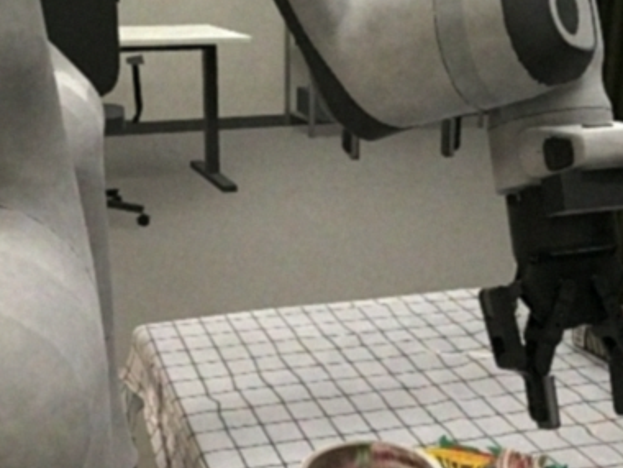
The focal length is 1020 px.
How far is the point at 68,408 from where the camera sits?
0.346 metres

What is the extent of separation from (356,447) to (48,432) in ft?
2.141

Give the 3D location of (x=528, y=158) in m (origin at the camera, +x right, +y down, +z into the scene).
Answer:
(0.148, -0.051, 0.702)

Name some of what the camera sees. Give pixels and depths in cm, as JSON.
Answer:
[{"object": "bowl", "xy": [335, 458], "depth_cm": 95.6}]

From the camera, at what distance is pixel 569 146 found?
66.3 cm

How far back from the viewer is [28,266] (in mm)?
374

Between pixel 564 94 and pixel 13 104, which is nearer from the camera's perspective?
pixel 13 104

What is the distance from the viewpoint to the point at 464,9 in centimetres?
63.4

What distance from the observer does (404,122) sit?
699 millimetres

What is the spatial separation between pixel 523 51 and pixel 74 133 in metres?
0.368

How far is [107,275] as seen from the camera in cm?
94.6

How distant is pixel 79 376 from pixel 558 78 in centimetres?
41.1

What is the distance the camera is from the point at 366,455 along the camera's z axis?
3.168ft

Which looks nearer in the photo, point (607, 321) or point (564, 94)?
point (564, 94)

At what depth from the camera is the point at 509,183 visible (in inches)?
28.33

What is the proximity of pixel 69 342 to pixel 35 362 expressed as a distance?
0.020 meters

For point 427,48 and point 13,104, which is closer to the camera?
point 13,104

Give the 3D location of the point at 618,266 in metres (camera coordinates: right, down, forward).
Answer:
(0.221, 0.024, 0.736)
